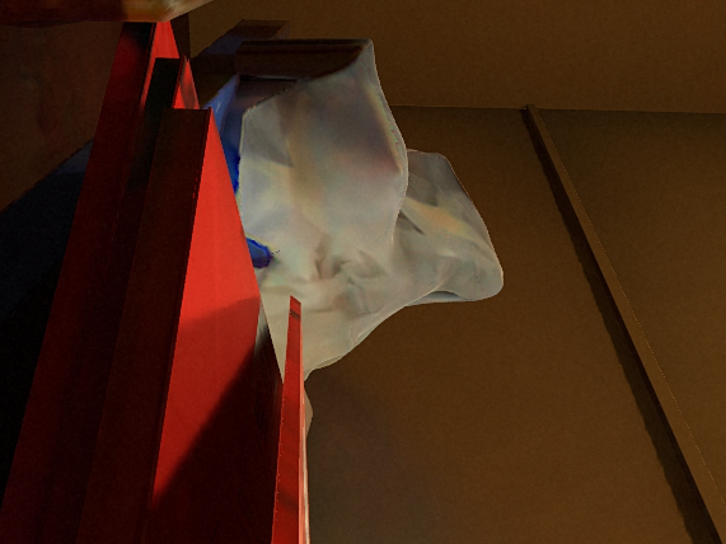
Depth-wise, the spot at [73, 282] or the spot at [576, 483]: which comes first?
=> spot at [73, 282]
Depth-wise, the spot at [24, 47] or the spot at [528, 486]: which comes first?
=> spot at [528, 486]
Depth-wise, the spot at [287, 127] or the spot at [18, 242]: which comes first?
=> spot at [18, 242]
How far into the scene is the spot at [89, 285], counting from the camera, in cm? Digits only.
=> 20.2
